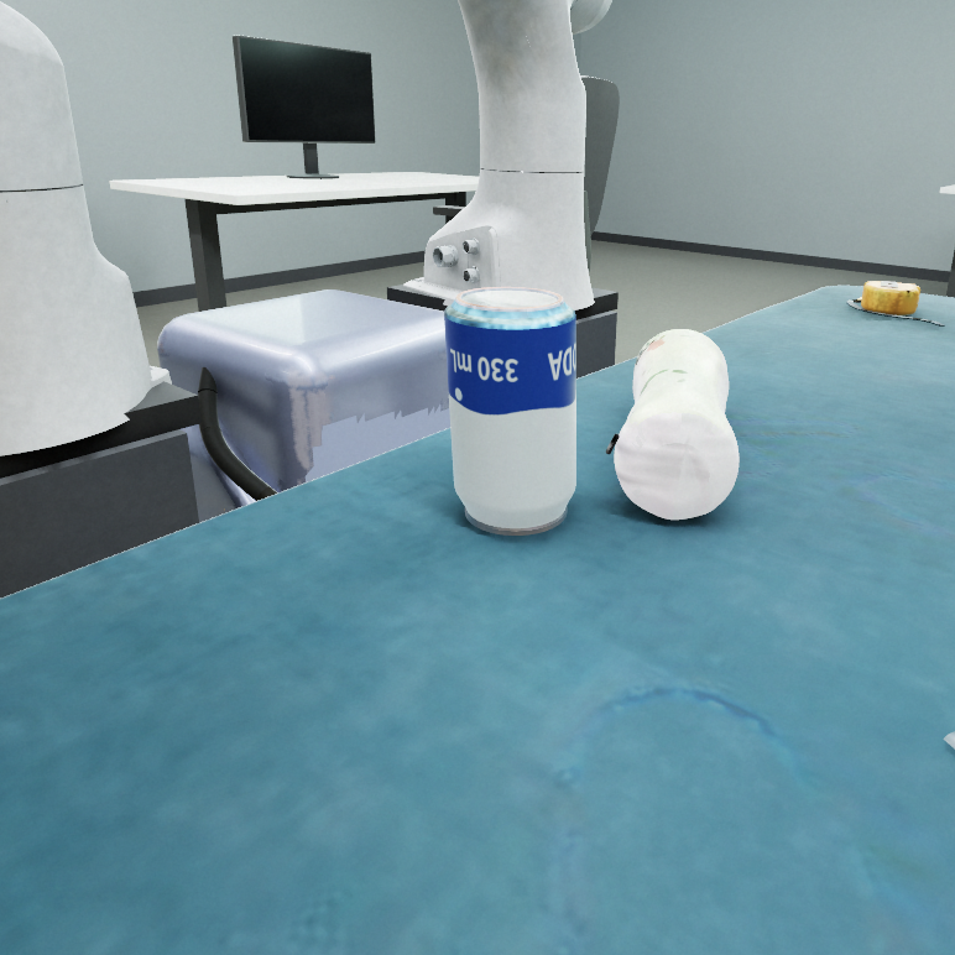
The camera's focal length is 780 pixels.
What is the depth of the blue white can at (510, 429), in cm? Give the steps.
Actual size ≈ 12.5 cm
Edge pixels: (510, 286), (510, 535)
Size in the image = 535 - 286 = 249 px
Distance = focal length · actual size / size in the image = 780 · 12.5 / 249 = 39.2 cm
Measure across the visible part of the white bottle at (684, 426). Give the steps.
Actual size ≈ 6.0 cm
Edge pixels: (632, 409), (736, 443)
Size in the image = √((736 - 632)² + (443 - 409)²) = 109 px
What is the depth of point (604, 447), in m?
0.500
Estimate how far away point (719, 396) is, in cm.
45.6
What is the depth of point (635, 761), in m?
0.250
